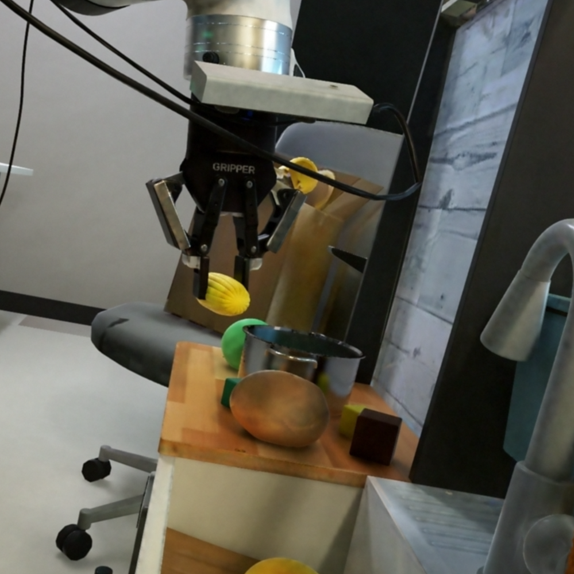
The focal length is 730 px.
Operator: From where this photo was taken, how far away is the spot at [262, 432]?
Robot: About 58.0cm.
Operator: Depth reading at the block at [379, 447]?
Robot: Roughly 60.2cm.
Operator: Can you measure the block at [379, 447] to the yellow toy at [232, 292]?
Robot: ~17.6cm
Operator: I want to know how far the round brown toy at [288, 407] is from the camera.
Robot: Estimated at 56.8cm.
